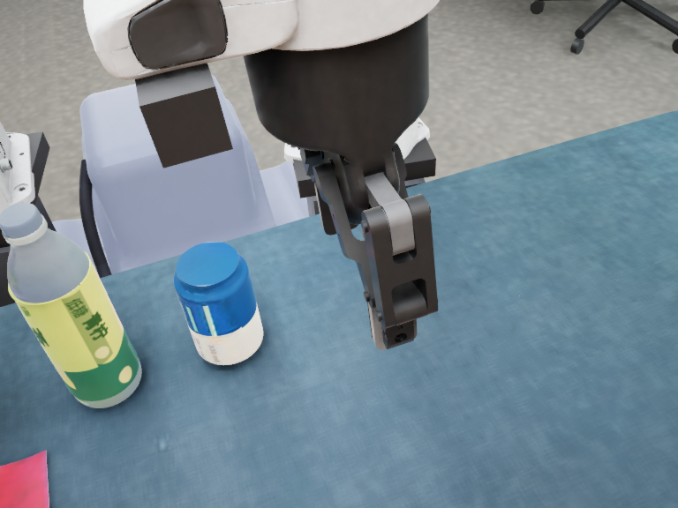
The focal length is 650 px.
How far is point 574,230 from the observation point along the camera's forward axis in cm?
71.5

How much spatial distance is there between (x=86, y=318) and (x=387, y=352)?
26.9cm

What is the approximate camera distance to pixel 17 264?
476 millimetres

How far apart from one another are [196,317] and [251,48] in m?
0.378

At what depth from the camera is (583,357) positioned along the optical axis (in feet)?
1.950

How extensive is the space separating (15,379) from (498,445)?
0.452m

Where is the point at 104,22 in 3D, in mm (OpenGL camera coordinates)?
(-73, 72, -201)

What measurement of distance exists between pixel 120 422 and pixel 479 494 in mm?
316

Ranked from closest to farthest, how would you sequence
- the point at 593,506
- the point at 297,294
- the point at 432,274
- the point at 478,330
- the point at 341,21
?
the point at 341,21
the point at 432,274
the point at 593,506
the point at 478,330
the point at 297,294

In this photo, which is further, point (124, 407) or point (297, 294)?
point (297, 294)

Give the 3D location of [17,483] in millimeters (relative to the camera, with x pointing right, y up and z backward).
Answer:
(-269, -192, -540)

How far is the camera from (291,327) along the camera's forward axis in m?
0.644

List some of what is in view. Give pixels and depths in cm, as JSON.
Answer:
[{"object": "bottle", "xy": [49, 275], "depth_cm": 48.0}]

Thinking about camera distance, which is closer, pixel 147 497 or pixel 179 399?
pixel 147 497

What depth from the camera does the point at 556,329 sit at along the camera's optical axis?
0.620m

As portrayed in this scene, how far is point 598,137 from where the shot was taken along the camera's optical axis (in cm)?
83.6

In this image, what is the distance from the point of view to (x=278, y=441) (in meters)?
0.554

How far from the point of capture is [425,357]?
607 mm
